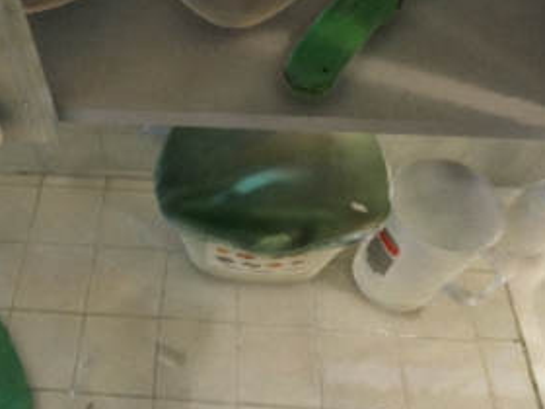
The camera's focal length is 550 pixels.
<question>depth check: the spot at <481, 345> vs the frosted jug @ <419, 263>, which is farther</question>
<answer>The farther one is the spot at <481, 345>.</answer>
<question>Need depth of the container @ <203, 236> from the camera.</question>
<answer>Looks like 0.673 m.</answer>
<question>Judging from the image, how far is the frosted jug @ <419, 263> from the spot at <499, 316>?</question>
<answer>That's roughly 0.231 m.</answer>
